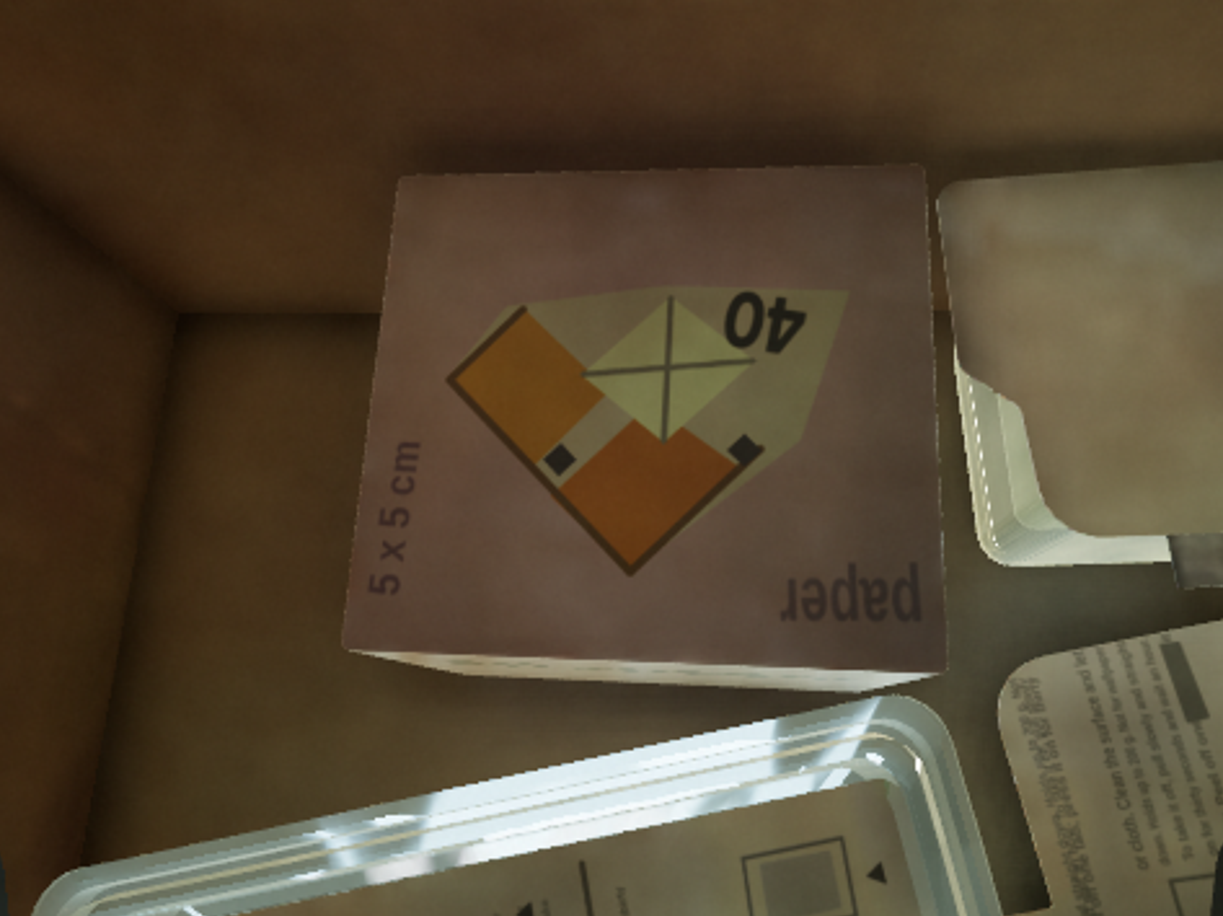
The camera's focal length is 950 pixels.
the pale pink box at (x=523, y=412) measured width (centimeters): 6
